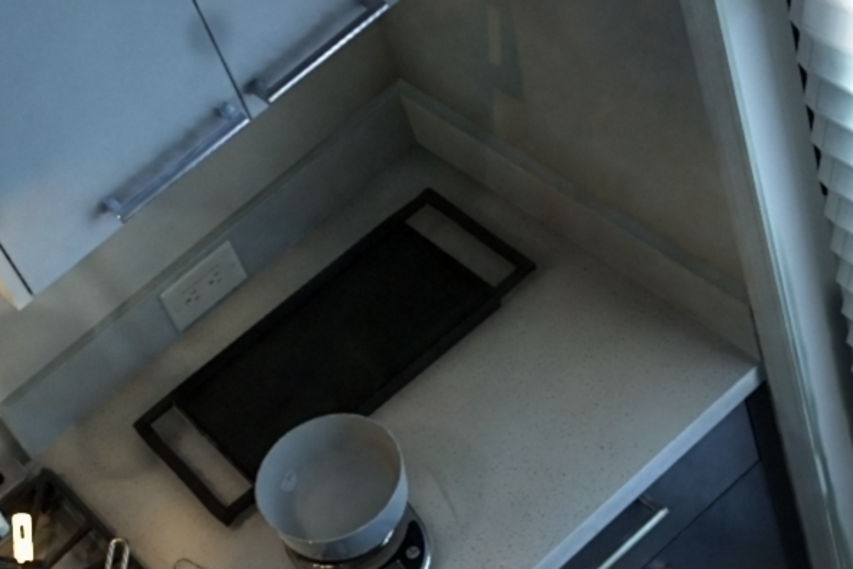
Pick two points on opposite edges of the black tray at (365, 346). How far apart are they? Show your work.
Physical size ≈ 52.2 cm
Opposite edges: (177, 478), (487, 229)
Size in pixels = √((487 - 177)² + (478 - 229)²) = 398 px
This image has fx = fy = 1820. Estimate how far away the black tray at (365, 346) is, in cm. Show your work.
Distance = focal length · physical size / size in pixels = 1820 · 52.2 / 398 = 238.7 cm
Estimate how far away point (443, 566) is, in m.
2.098
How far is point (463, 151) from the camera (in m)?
2.466
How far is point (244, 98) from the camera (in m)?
1.946
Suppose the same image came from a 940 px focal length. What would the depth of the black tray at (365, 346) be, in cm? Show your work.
Distance = focal length · physical size / size in pixels = 940 · 52.2 / 398 = 123.3 cm
